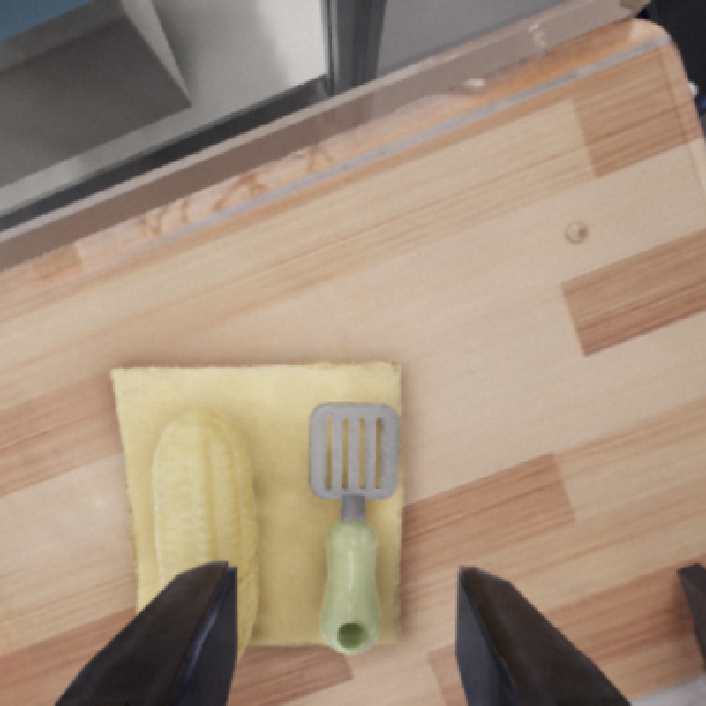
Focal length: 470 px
**Question:** How far must the jaws travel forward to reach the level of pixel column 387, row 570?
A: 0.036 m B: 0.009 m C: 0.018 m D: 0.072 m
**Answer:** D

**Question:** Vertical offset of pixel column 316, row 398 w.r.t. gripper axis, end-effector frame.
A: up: 0.037 m B: down: 0.037 m
**Answer:** A

**Question:** Is pixel column 387, row 570 left or right of the gripper, and by how much?
**Answer:** right: 0.016 m

**Question:** What's the distance from the claw tips to pixel column 392, row 503?
A: 0.126 m B: 0.077 m
**Answer:** B

**Question:** Measured only along the gripper's pointing direction, how far away from the fingertips is pixel column 316, row 398?
A: 0.245 m B: 0.134 m C: 0.073 m
**Answer:** C

**Question:** Need to know: does aligning with pixel column 316, row 398 require a leftward move of the jaws?
A: No B: Yes
**Answer:** B

